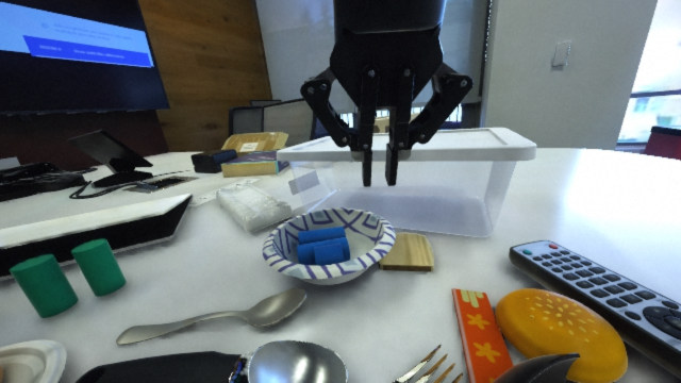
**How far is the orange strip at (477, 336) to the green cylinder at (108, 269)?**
14.7 in

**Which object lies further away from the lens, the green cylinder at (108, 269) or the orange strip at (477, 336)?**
The green cylinder

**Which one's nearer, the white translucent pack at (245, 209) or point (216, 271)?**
Point (216, 271)

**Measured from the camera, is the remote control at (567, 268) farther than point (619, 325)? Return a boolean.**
True

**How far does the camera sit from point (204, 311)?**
9.0 in

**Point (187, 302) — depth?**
9.5 in

